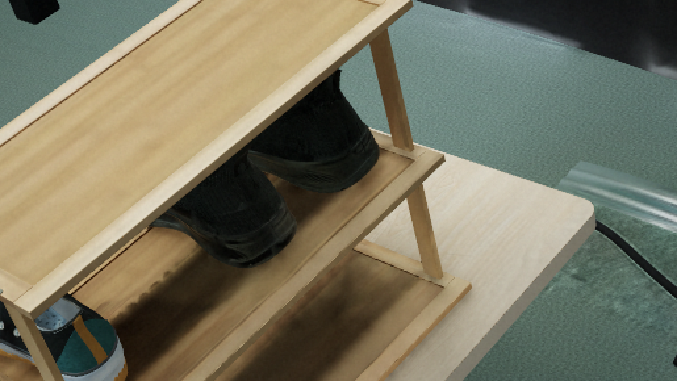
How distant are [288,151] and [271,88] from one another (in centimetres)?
17.6

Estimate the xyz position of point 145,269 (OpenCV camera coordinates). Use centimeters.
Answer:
(-19.0, 7.8, 126.9)

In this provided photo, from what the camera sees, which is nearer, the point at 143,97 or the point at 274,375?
the point at 143,97

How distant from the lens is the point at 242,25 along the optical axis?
122.4 cm

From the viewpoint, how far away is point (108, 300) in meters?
1.245

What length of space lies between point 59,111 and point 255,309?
254mm

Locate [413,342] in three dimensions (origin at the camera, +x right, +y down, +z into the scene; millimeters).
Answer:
(79, 161, 1364)

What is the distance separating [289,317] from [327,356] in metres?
0.083

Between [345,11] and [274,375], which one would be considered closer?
[345,11]

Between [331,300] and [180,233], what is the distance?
0.734 feet

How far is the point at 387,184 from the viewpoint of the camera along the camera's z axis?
129.0cm

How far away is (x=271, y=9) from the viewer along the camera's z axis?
4.054 ft

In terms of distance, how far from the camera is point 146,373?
1.155 m

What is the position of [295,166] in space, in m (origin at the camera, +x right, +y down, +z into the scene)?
(-0.044, -0.025, 1.301)

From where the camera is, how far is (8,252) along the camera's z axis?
1.026 m

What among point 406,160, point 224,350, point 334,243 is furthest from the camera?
point 406,160

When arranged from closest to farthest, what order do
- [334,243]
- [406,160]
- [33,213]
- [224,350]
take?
[33,213], [224,350], [334,243], [406,160]

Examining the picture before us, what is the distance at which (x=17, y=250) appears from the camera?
102.6 centimetres

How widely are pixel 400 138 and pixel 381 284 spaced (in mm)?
207

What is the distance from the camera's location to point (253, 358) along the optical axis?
4.599ft

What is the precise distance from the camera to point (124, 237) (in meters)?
1.008

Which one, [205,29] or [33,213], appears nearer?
[33,213]

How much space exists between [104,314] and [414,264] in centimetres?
38.5
